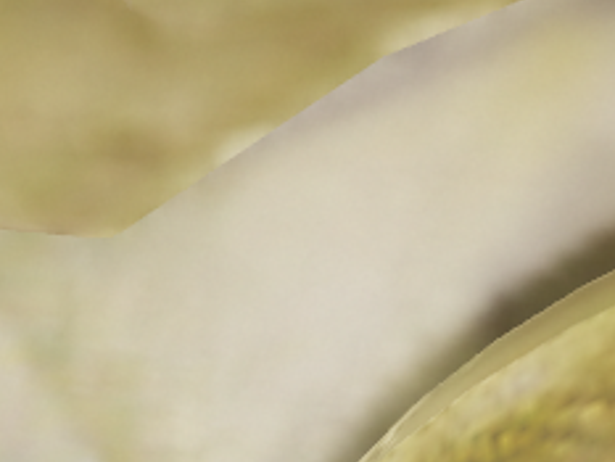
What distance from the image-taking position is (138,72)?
0.333 feet

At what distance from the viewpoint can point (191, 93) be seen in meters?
0.10

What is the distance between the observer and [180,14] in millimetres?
95

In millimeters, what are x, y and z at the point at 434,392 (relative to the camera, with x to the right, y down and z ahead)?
(10, 13, 125)

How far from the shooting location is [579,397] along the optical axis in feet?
0.35

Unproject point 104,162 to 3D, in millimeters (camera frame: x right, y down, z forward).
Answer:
(-14, -5, 107)

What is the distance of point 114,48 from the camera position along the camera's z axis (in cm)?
9.9

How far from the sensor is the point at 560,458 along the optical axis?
0.348ft

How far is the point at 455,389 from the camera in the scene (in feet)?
0.40

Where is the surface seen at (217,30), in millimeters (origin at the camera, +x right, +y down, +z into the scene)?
(-6, -13, 98)

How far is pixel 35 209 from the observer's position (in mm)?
108

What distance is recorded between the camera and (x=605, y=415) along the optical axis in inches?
4.15
